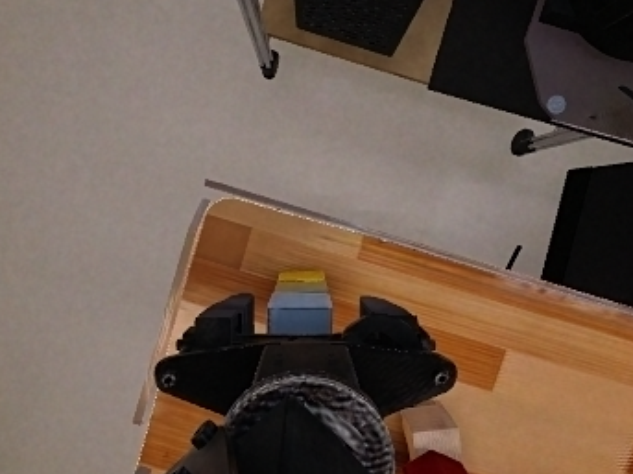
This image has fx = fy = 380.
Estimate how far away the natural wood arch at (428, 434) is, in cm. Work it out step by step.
Actual size ≈ 3.4 cm
Endpoints: (406, 437), (459, 431)
Apparent size = √((459 − 406)² + (437 − 431)²) = 53 px
Depth = focal length × actual size / apparent size = 380 × 3.4 / 53 = 24.4 cm
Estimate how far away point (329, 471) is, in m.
0.07
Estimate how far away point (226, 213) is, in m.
0.26
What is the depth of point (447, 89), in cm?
20.9
